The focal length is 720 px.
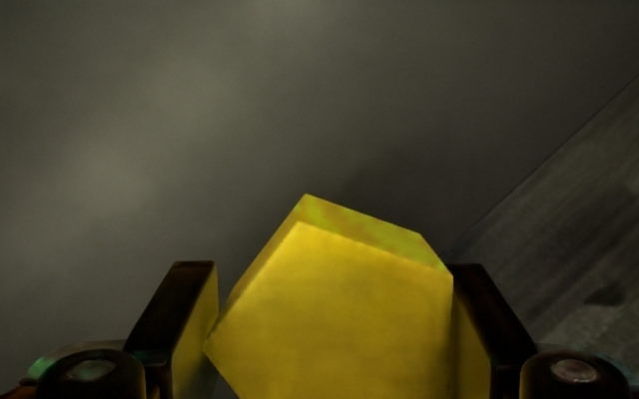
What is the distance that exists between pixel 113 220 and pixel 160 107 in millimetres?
34

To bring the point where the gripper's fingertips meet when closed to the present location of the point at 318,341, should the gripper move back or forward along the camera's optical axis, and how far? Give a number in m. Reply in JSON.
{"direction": "back", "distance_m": 0.018}

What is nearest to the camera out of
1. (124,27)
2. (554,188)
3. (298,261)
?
(298,261)

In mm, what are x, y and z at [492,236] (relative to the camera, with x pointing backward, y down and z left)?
(-929, 48, -223)

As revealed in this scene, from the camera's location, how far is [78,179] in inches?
7.73

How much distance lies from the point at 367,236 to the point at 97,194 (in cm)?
10.5

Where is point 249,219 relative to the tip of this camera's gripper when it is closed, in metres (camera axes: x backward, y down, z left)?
(-0.068, -0.015, 0.021)

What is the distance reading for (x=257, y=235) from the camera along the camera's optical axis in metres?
0.198

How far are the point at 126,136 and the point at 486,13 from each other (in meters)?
0.102

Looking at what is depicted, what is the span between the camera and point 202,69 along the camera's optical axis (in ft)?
0.632

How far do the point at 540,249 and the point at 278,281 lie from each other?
34.35 inches

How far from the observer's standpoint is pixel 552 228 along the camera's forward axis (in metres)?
0.928

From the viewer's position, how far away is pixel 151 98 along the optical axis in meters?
0.194

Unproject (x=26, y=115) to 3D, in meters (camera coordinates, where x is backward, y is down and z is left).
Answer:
(-0.194, -0.023, 0.079)

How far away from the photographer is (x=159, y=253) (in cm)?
19.9

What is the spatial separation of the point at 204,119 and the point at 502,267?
79.4cm

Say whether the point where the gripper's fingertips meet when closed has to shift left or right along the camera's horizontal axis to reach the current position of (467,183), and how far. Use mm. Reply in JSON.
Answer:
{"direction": "right", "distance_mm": 39}

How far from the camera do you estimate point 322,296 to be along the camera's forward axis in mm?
111

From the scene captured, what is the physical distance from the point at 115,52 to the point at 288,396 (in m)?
0.117

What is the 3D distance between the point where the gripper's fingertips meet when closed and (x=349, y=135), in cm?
7.6

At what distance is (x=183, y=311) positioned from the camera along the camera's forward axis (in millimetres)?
103

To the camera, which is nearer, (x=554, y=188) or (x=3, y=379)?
(x=3, y=379)

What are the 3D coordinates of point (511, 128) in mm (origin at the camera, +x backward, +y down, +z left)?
(-195, -19, -52)

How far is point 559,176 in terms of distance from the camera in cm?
92.0

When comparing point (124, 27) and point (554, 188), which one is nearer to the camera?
point (124, 27)

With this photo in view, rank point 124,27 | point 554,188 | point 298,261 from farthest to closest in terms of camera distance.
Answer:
point 554,188, point 124,27, point 298,261
